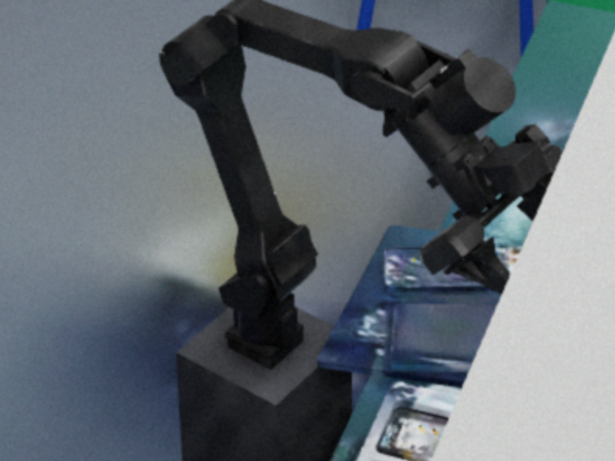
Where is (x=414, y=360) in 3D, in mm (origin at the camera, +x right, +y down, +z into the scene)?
(117, 142, 2630)

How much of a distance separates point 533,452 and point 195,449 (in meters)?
1.874

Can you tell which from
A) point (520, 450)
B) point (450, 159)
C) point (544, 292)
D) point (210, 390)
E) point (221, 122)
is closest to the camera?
point (520, 450)

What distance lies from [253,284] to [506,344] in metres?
1.627

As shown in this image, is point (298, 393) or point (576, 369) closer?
point (576, 369)

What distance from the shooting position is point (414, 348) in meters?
2.645

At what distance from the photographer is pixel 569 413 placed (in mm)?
922

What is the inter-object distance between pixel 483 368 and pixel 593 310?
57 mm

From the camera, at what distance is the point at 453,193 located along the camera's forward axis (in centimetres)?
231.6

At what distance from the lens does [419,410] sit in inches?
102.46

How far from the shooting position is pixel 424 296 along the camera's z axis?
2.730m

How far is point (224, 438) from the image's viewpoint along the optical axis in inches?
106.73

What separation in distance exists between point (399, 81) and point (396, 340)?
44.6cm

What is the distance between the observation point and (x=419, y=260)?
2.768m

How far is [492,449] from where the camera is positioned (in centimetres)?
90.8

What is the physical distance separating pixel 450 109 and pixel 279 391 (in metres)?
0.500

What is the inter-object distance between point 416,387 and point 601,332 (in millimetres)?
1667

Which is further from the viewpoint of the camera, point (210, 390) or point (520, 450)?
point (210, 390)

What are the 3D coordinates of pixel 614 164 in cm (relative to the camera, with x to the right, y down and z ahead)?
(13.2, -2.8, 103.8)

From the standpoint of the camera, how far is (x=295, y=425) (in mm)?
2673

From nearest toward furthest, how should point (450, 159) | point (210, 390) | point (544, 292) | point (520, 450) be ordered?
point (520, 450), point (544, 292), point (450, 159), point (210, 390)

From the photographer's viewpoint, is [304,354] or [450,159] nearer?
[450,159]

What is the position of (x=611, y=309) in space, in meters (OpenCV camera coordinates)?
(0.122, 0.032, 0.967)
